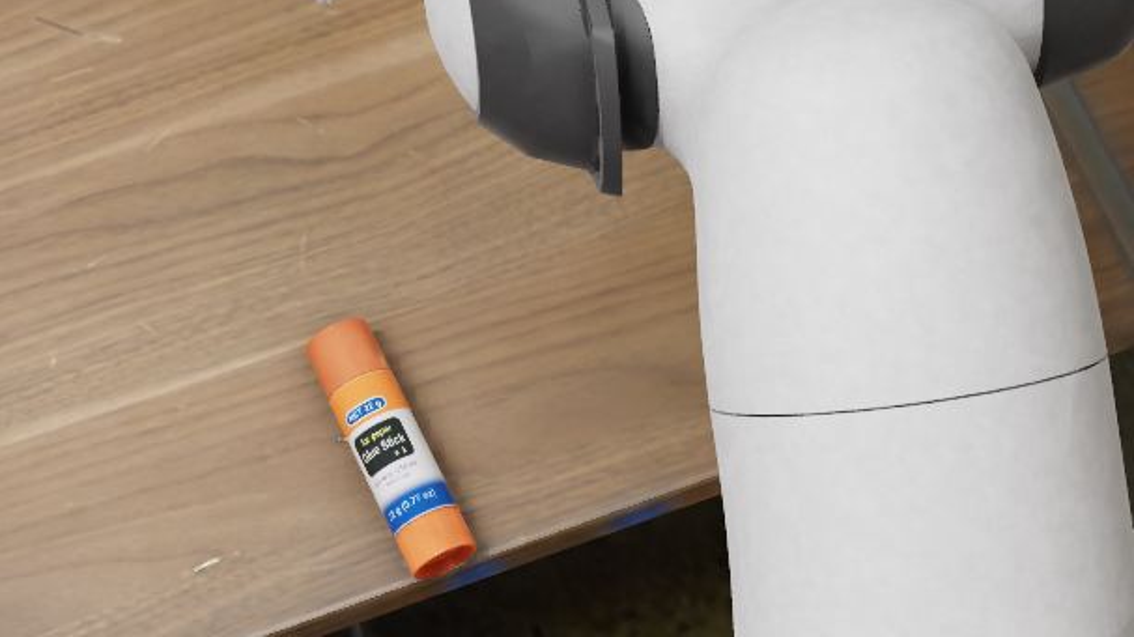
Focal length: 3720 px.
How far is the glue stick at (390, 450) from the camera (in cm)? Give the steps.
True span ≈ 8.3 cm
Opposite edges: (355, 377), (448, 569)
Span in the image = √((448 - 355)² + (569 - 377)²) = 213 px
Distance from the camera = focal length × true span / span in the image = 3720 × 8.3 / 213 = 145.0 cm
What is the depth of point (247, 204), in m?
1.525
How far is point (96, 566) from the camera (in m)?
1.450
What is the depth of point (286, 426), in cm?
148.0
